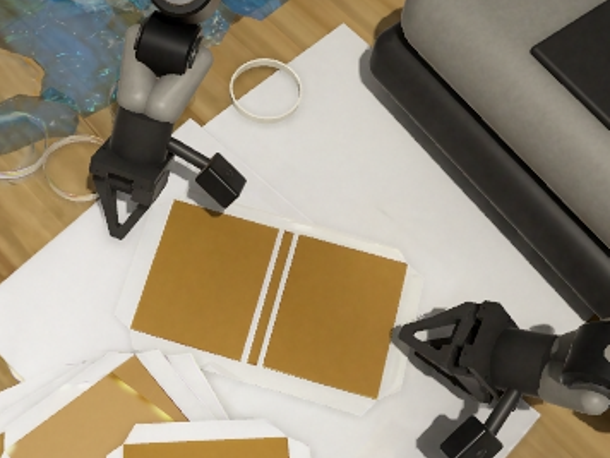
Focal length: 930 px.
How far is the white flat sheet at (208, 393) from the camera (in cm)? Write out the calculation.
Actual span ≈ 8.2 cm
Edges: (177, 355), (229, 419)
Apparent span = sqrt((229 - 177)^2 + (419 - 355)^2) = 82 px
Distance = focal length * actual span / apparent span = 930 * 8.2 / 82 = 93.0 cm
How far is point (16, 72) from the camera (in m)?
1.065
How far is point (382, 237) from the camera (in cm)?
99.1
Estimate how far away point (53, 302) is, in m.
0.954
